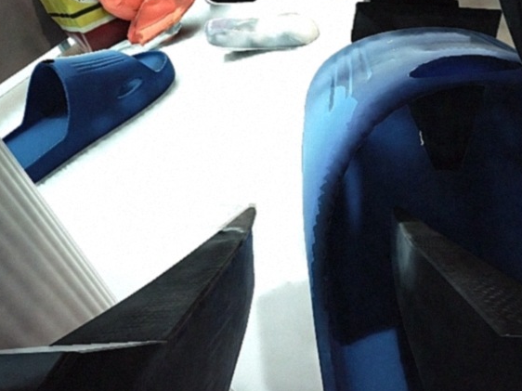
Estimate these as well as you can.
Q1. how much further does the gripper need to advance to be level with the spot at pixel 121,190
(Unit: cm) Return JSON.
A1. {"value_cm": 24.3}

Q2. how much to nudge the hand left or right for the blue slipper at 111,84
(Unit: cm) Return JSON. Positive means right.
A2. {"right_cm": -23.0}

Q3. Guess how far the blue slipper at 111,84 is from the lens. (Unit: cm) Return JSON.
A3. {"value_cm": 47.9}

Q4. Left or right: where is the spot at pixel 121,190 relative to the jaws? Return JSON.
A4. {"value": "left"}

